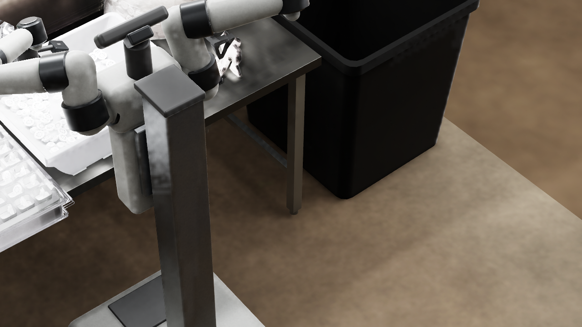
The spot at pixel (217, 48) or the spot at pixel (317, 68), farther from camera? The spot at pixel (317, 68).
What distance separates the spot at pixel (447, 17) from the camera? 3.60 m.
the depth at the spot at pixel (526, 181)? 4.02 m.
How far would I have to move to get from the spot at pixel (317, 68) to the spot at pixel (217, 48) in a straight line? 0.66 m.
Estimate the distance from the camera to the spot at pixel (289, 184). 3.79 m.
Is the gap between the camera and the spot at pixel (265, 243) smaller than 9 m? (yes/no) Yes.
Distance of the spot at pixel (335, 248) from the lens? 3.80 m.
